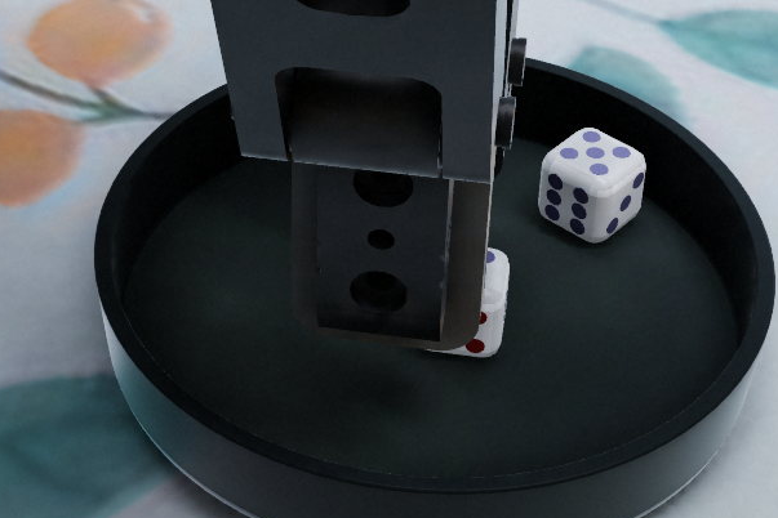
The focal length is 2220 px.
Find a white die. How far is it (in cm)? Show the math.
Location: (592, 163)
Edges: (567, 230), (615, 139)
Span in pixels = sqrt((615 - 567)^2 + (230 - 139)^2) = 103 px
Actual span ≈ 1.4 cm
Distance from the camera = focal length * actual span / span in pixels = 2220 * 1.4 / 103 = 30.2 cm
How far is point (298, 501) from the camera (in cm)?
25.2
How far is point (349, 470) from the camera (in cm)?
24.7
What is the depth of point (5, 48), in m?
0.339
